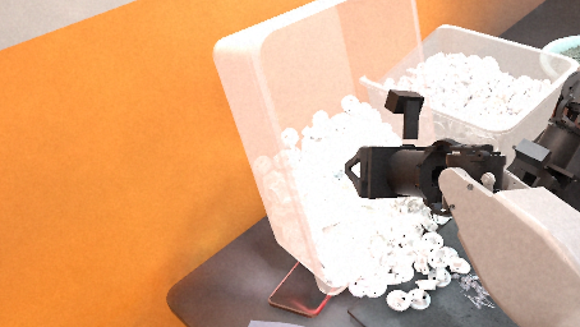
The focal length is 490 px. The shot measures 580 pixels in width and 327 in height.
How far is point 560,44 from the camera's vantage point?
1.107 m

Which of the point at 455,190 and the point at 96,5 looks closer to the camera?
the point at 455,190

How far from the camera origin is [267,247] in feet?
2.686

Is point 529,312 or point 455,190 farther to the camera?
point 455,190

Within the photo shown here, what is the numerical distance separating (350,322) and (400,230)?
16.9 cm

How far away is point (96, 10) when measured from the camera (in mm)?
540

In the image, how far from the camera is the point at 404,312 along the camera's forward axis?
683 mm

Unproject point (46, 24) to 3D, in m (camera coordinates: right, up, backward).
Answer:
(-0.241, 0.138, -0.512)

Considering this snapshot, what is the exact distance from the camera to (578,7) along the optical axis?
4.599 feet

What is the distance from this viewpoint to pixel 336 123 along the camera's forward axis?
80.1cm

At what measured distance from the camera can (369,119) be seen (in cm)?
83.9

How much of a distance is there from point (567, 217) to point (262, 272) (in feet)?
1.536

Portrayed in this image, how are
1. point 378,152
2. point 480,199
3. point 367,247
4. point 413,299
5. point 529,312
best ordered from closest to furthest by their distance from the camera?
point 529,312 → point 480,199 → point 378,152 → point 413,299 → point 367,247

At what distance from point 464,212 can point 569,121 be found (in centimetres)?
36.5

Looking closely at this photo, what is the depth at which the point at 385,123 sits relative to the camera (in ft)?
2.774

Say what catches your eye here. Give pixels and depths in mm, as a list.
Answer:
- tipped clear bin [382, 45]: 768 mm

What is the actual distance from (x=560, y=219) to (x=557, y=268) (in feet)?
0.186

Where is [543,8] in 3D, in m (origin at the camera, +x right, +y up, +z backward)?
(0.755, 0.462, -1.416)
